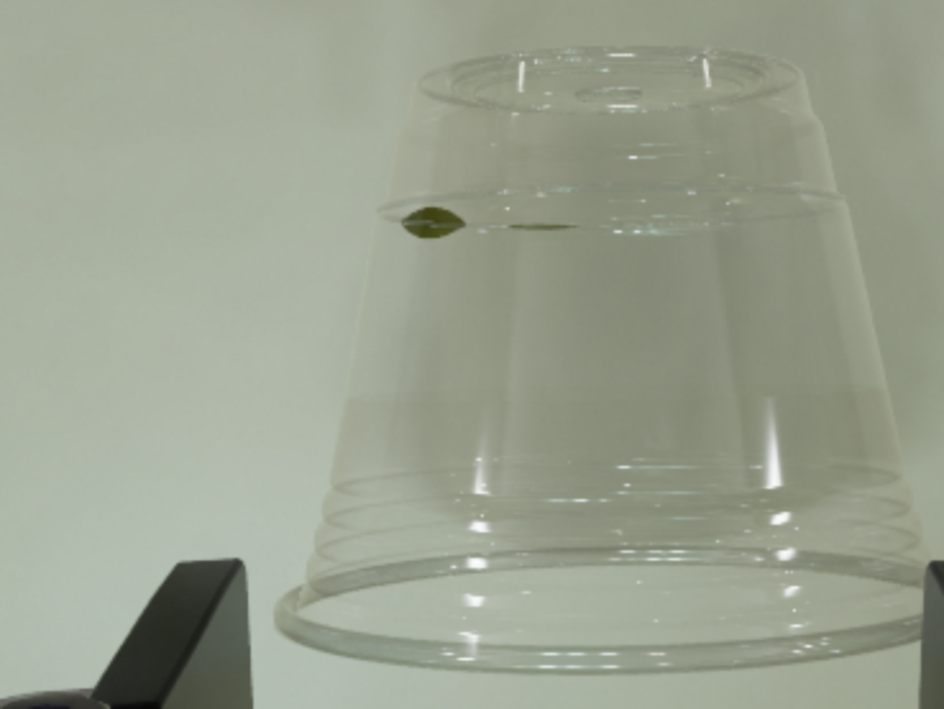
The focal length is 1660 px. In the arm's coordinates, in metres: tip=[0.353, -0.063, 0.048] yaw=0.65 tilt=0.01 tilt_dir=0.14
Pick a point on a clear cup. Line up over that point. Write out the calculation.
Clear cup: at (663, 323)
Spot straight below the gripper: (582, 594)
Error right in the picture ≈ 0.009 m
Error up in the picture ≈ 0.028 m
Picture right, in the arm's axes = (cos(yaw), sin(yaw)) = (cos(0.65), sin(0.65)) = (0.796, 0.605)
Picture up, in the arm's axes = (-sin(yaw), cos(yaw)) = (-0.605, 0.796)
Move = error right · picture right + error up · picture up = 0.009 · (0.796, 0.605) + 0.028 · (-0.605, 0.796) = (-0.010, 0.028) m
Goal = tip + move = (0.353, -0.063) + (-0.010, 0.028) = (0.343, -0.035) m
Distance to move = √((-0.010)² + 0.028²) = 0.030 m
Lined up before the move (within 0.02 m)? 0.030 ≥ 0.02, so no
